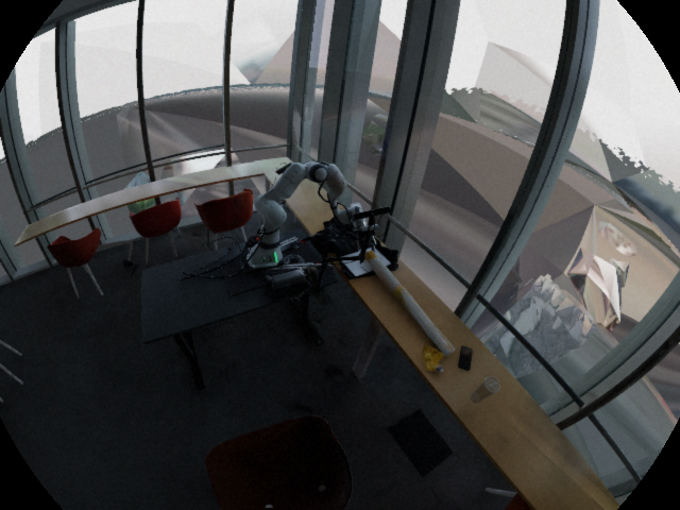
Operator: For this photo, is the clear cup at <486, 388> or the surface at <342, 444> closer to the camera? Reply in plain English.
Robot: The clear cup at <486, 388>, I think.
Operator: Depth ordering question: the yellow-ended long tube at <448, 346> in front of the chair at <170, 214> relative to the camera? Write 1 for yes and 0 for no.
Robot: 1
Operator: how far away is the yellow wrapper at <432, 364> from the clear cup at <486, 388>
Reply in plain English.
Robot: My estimate is 31 cm.
